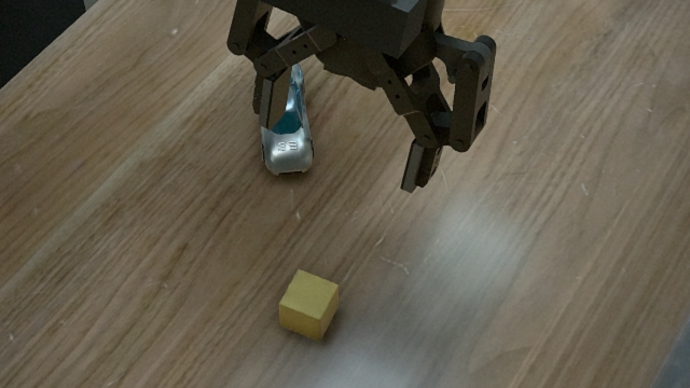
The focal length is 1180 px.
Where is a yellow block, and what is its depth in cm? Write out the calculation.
Position in the image: (305, 300)
Edges: (297, 332), (320, 277)
Size in the image = sqrt((320 - 297)^2 + (332 - 277)^2) = 60 px
True size ≈ 3.5 cm
Distance = focal length * true size / size in the image = 1180 * 3.5 / 60 = 68.8 cm
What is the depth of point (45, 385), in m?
0.663
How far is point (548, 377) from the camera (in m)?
0.670
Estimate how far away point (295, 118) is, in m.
0.754
